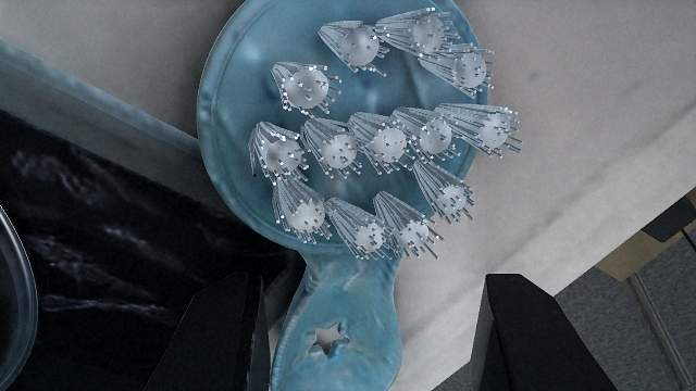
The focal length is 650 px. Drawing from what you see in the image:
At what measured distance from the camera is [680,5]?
0.093 metres

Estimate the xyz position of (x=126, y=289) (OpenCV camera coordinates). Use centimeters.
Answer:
(-4.2, 1.8, 12.3)

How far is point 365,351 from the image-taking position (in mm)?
139

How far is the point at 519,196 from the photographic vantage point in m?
0.115

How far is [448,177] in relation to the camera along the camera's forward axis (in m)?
0.082

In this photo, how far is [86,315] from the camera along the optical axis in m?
0.127

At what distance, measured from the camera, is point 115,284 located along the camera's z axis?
122 mm

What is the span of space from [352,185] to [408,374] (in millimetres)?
73

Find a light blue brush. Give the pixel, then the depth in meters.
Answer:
[382,155], 0.075 meters

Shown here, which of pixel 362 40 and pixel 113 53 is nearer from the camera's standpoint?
pixel 362 40

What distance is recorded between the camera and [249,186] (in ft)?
0.281

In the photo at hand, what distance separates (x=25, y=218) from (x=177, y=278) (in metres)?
0.028

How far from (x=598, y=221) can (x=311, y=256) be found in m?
0.058

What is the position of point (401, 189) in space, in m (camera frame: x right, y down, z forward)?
(0.008, -0.001, 0.093)

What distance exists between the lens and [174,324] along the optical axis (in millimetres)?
129

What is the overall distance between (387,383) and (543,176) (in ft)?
0.189

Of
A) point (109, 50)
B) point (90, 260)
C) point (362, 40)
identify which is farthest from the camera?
point (90, 260)

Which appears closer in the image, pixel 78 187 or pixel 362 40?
pixel 362 40
